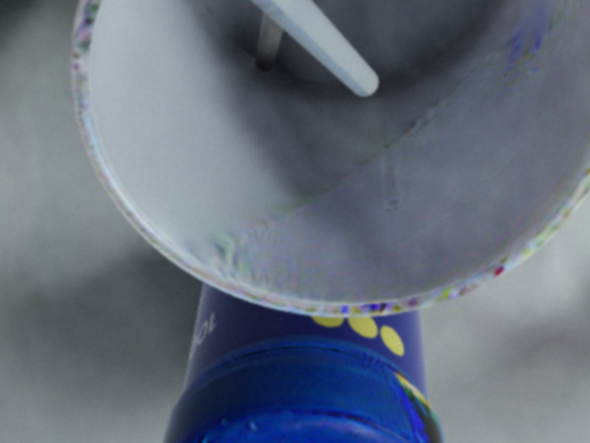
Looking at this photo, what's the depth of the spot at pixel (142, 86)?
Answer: 18.2 centimeters
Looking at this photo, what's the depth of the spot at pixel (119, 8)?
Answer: 16.7 centimeters
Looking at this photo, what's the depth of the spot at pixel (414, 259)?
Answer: 18.0 centimeters
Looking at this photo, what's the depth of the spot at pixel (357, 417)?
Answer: 20.1 centimeters
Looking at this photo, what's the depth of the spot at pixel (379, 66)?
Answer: 23.6 centimeters
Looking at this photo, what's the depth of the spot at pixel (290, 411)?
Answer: 20.0 centimeters
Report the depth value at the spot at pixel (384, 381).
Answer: 21.2 centimeters
